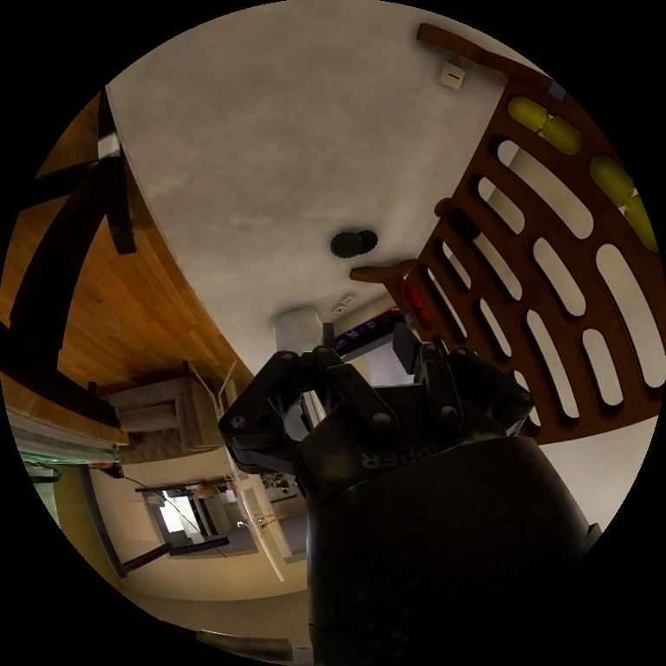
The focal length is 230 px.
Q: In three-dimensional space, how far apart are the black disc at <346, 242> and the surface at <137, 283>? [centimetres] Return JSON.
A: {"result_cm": 107.3}
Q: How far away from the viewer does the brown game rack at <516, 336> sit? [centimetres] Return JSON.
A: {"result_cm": 12.6}
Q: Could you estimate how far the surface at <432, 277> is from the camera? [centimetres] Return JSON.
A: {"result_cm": 36.7}
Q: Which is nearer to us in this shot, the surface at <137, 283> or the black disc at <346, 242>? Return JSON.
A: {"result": "black disc at <346, 242>"}
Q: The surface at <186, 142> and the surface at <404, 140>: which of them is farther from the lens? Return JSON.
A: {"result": "surface at <404, 140>"}
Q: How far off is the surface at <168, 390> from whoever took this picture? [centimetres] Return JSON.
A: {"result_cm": 143.6}
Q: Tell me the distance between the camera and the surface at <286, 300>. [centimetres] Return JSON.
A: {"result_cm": 28.8}
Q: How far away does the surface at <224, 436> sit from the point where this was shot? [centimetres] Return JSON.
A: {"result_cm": 6.8}
